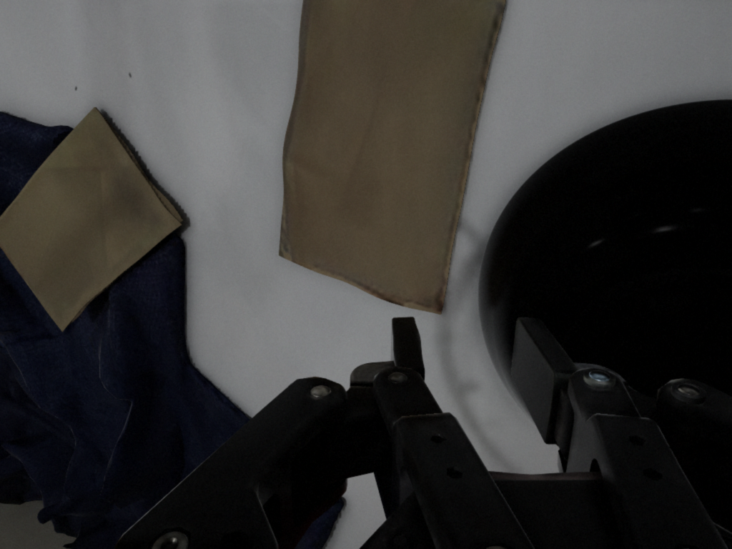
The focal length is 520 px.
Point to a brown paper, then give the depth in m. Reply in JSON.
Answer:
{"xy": [99, 231], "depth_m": 0.393}

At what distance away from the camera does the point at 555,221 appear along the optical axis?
8.75 inches

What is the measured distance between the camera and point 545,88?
236mm

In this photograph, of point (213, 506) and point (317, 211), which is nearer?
point (213, 506)

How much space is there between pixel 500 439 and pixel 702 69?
220 millimetres

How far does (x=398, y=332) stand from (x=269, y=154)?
20.3cm

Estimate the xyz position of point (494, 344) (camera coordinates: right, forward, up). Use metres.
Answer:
(0.066, 0.270, -0.036)

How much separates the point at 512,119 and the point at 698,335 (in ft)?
0.402

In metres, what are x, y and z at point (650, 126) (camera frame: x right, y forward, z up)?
(0.115, 0.212, 0.060)

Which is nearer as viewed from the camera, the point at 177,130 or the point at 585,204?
the point at 585,204

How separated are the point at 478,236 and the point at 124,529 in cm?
57.3

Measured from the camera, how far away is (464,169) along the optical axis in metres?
0.266

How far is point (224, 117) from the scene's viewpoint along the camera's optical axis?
0.327 m

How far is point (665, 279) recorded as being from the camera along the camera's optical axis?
0.185 m

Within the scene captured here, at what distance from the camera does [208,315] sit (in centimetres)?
40.4

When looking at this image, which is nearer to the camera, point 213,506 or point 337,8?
point 213,506

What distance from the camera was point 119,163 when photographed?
1.222 ft

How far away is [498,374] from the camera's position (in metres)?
0.288
